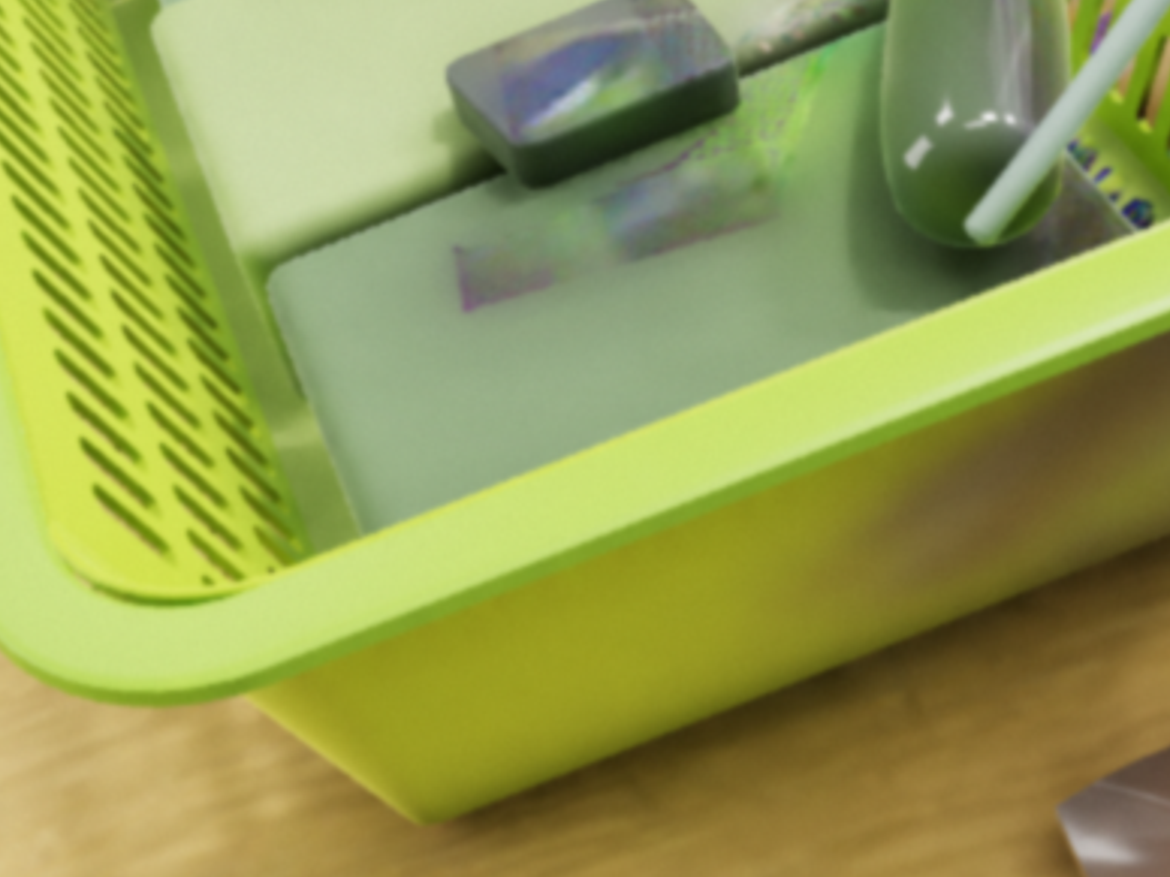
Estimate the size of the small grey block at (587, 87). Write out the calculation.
Actual size: about 3.7 cm
Edge pixels: (471, 135), (720, 34)
Apparent size = sqrt((720 - 471)^2 + (135 - 34)^2) = 269 px
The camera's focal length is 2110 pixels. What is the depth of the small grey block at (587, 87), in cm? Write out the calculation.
Distance = focal length * actual size / apparent size = 2110 * 3.7 / 269 = 29.0 cm
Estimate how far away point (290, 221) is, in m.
0.30
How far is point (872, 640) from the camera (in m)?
0.27
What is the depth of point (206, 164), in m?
0.32
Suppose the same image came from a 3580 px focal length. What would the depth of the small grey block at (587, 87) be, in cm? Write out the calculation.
Distance = focal length * actual size / apparent size = 3580 * 3.7 / 269 = 49.2 cm
